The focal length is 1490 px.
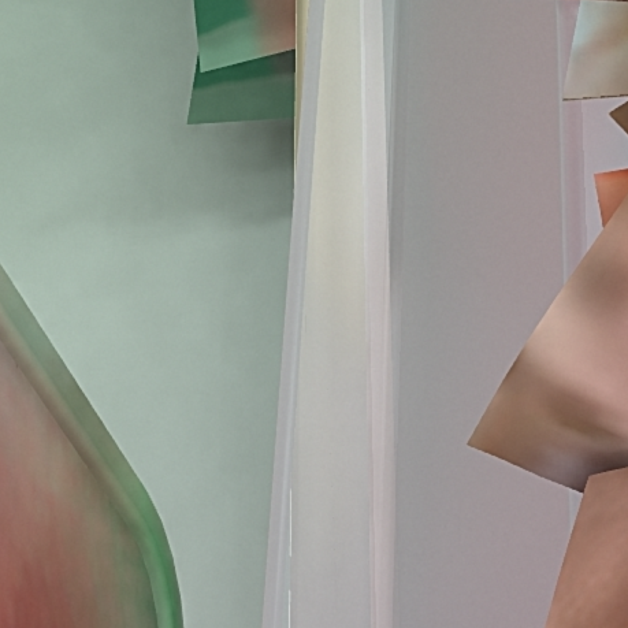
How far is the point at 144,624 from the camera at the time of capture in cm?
21.3

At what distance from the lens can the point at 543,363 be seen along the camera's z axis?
0.178 m

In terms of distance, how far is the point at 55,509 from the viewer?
18.7cm

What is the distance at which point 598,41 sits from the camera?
271 millimetres

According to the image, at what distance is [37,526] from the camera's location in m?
0.181

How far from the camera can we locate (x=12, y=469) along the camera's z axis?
176 mm

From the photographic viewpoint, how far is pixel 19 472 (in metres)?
0.178
